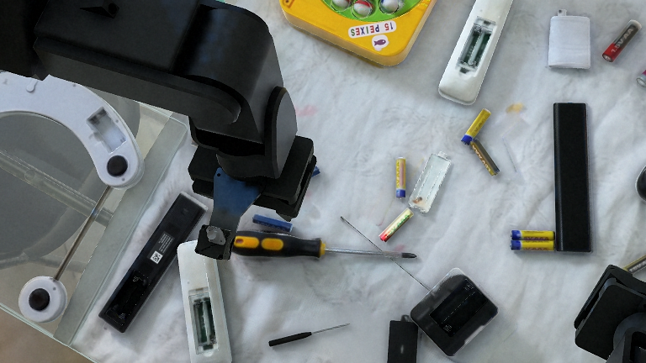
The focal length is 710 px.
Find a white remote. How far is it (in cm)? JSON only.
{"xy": [460, 86], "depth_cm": 75.8}
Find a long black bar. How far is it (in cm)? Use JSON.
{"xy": [566, 128], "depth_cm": 75.1}
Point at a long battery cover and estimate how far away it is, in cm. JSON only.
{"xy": [436, 176], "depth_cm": 76.3}
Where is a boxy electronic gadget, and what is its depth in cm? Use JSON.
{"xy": [444, 316], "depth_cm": 72.0}
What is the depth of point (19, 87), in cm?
82.8
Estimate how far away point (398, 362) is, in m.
0.728
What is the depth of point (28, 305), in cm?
77.4
